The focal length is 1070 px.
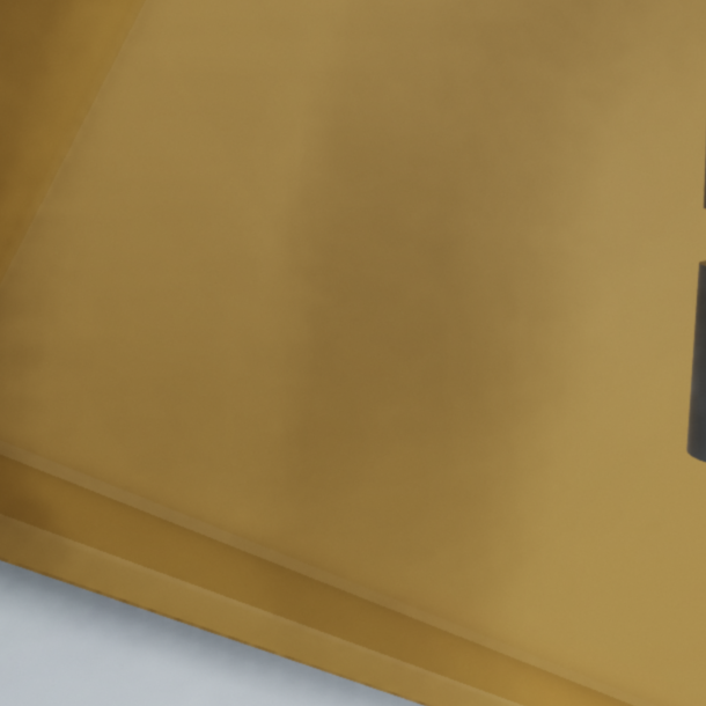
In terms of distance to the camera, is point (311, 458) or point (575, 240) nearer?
point (311, 458)

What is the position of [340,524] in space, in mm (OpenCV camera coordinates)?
(-3, 39, 243)

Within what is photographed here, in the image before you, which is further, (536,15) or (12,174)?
(536,15)

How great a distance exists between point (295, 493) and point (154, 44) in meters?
0.10

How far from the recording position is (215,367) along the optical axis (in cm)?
22.1

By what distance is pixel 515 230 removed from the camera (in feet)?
0.83

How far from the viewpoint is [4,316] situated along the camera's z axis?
0.20 metres

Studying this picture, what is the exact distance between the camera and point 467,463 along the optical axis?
0.844ft

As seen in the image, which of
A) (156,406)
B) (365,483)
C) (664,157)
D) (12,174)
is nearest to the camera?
(12,174)

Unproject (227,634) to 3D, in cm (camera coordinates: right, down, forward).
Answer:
(-2.6, 5.8, 21.9)

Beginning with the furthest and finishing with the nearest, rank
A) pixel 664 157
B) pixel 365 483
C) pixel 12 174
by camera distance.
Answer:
pixel 664 157
pixel 365 483
pixel 12 174

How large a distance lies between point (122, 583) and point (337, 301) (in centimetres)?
7.4

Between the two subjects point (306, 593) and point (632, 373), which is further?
point (632, 373)

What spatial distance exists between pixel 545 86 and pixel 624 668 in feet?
0.52

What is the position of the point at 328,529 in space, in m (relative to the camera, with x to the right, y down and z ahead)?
(-0.006, 0.040, 0.241)

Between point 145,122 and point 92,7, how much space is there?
2.4 cm

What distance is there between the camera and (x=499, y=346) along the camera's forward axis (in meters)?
0.26

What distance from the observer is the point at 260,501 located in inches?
9.12

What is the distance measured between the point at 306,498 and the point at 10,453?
2.59 inches

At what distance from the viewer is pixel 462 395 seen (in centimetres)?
25.3

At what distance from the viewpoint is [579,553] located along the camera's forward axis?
11.04 inches

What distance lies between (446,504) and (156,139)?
0.360 ft

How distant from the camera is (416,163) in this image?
0.24 metres
